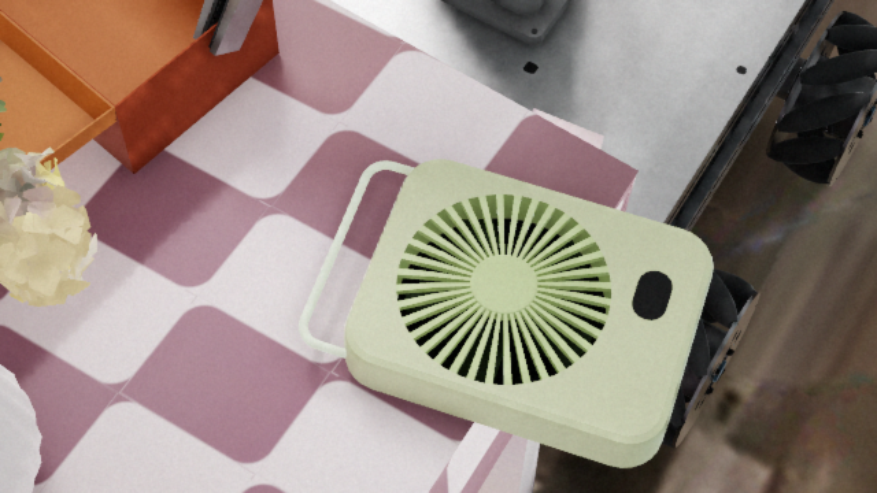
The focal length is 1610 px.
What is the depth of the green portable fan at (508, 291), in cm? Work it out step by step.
Real size ≈ 13.6 cm
Edge pixels: (468, 420), (542, 187)
Apparent size = √((542 - 468)² + (420 - 187)²) = 244 px
Distance from the camera = focal length · real size / apparent size = 1610 · 13.6 / 244 = 89.7 cm
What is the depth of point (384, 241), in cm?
86.8
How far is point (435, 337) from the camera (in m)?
0.84
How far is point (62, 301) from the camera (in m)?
0.55
